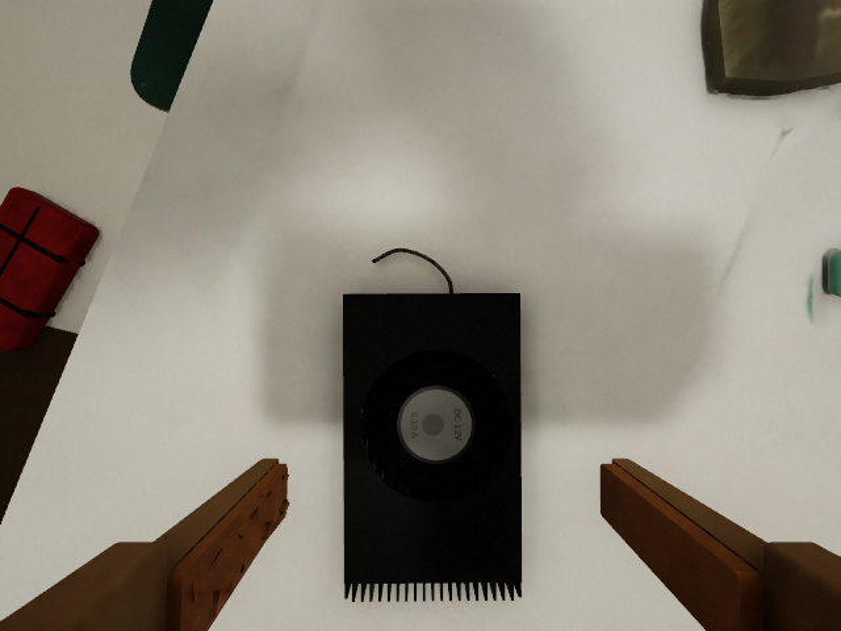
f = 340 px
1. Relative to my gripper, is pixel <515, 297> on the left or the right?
Right.
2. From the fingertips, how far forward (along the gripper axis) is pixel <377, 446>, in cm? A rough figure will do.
4 cm.
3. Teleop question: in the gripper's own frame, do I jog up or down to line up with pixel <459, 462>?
Down.
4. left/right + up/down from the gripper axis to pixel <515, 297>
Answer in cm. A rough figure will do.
Right: 2 cm; up: 5 cm.
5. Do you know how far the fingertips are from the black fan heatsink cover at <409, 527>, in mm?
36 mm.
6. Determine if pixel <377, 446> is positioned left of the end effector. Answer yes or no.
Yes.
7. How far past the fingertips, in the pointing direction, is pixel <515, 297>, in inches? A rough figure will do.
1 in.
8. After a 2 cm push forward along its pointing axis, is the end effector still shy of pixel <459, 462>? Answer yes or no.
Yes.
